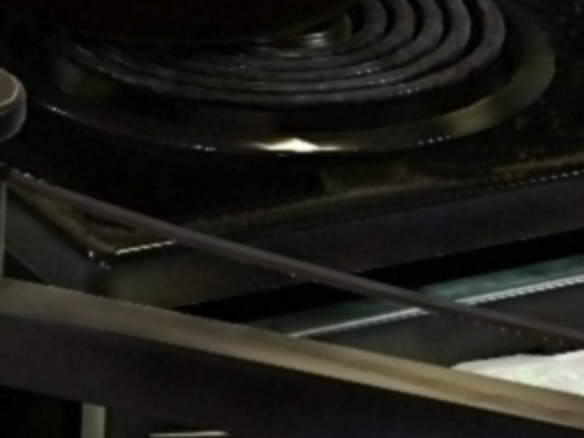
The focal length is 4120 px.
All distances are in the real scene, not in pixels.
(1) Give me the direct distance from point column 23, row 397 to point column 571, row 177. Round it.
Solution: My estimate is 0.2 m.
(2) Tell me: point column 579, row 325 or point column 493, row 389, which is nearer the camera?
Solution: The closer one is point column 493, row 389.
(3) Distance of point column 523, row 209 from camera < 2 m?
Solution: yes
(4) Distance, point column 265, row 219 to point column 523, row 209? Round it.
Solution: I'd say 0.1 m.
(5) From the camera, how far is point column 379, row 345? Round it.
Solution: That's 1.5 m.
